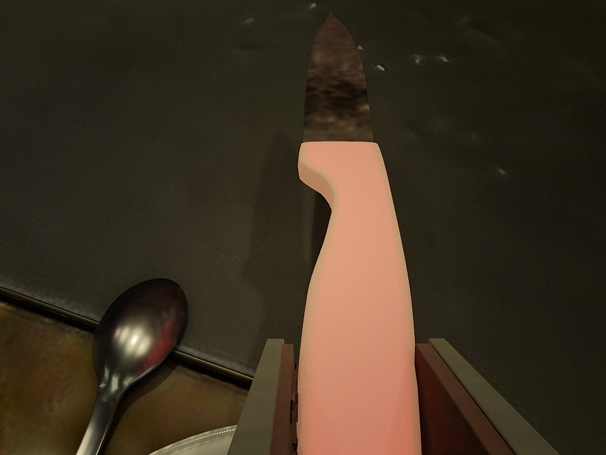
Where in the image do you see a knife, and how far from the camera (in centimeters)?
(348,168), 14.4 centimeters

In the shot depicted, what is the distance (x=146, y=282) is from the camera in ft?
0.634

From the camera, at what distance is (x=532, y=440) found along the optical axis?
6.5 cm

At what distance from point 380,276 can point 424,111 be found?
185 millimetres

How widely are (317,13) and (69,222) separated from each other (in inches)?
9.15

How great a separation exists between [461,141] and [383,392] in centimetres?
19.1

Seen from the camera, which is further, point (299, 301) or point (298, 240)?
point (298, 240)

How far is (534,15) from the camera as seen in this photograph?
361mm

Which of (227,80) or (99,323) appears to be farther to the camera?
(227,80)

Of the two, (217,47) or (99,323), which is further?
(217,47)

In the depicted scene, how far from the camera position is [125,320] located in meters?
0.175

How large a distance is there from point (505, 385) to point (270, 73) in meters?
0.217

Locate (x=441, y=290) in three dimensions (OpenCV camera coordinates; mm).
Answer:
(54, 24, 198)

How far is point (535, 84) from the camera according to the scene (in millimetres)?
299

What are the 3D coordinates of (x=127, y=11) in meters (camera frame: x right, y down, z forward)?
(-0.124, -0.153, 0.358)

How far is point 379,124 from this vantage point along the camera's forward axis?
0.888 feet

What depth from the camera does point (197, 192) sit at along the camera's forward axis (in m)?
0.233

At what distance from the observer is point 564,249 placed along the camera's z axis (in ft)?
0.697

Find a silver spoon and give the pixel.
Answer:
(150, 334)
